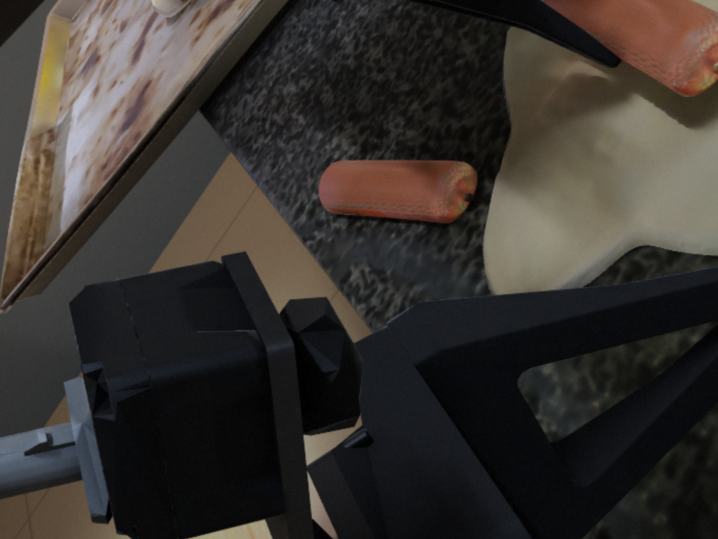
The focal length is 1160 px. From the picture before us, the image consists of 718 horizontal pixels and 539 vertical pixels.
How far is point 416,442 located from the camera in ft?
0.679

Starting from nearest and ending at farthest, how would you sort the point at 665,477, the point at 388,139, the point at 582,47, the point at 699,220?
the point at 665,477 < the point at 699,220 < the point at 582,47 < the point at 388,139

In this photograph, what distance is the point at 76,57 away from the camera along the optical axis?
1.044m

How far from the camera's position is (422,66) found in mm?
528

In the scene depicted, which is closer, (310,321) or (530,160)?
(310,321)

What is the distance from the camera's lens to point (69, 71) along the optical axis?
3.411ft

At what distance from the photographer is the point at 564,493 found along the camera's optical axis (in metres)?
0.246

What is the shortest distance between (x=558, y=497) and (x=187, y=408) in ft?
0.446

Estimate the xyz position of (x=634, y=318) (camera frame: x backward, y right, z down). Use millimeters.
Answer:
(-228, 54, 10)

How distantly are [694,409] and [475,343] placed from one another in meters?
0.056

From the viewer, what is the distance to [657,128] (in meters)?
0.367

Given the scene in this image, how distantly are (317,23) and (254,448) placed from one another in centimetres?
53.7

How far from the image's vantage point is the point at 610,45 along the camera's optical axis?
0.373 meters

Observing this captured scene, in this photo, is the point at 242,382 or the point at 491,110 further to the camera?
the point at 491,110

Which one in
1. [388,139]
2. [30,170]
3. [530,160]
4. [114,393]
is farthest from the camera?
[30,170]

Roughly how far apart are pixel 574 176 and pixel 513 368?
183 mm

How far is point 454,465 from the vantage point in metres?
0.197

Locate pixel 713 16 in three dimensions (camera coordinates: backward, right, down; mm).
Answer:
(-334, 101, -72)

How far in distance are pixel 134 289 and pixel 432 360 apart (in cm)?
8.9

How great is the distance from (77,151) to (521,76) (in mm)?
522

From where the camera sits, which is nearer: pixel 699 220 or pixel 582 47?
pixel 699 220

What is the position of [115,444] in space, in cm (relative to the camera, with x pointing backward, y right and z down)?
(-12.9, -2.7, 2.0)

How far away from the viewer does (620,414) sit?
9.84 inches
